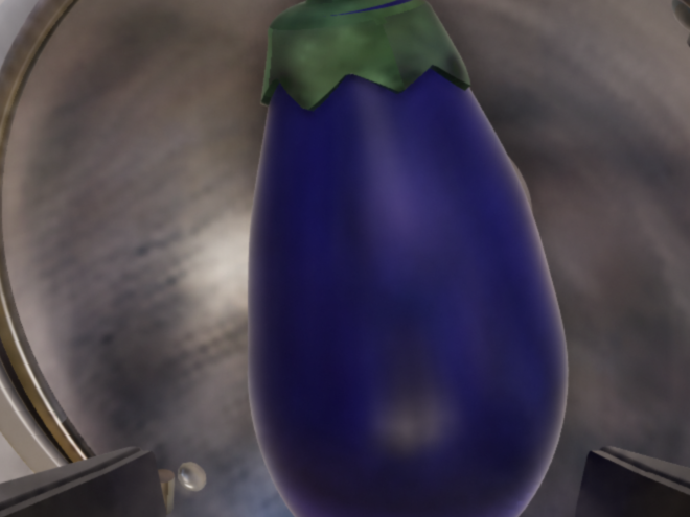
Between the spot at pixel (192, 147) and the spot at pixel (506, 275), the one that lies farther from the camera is the spot at pixel (192, 147).
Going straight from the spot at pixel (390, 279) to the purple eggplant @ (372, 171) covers 1.1 cm.
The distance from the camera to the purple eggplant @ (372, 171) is 10.1 cm.
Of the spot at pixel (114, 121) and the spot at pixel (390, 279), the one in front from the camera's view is the spot at pixel (390, 279).
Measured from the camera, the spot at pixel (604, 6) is 10.6 cm away.
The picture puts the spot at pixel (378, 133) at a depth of 10.1 cm.
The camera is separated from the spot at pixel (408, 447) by 10.4 cm.
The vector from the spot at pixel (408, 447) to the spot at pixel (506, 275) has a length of 2.1 cm.
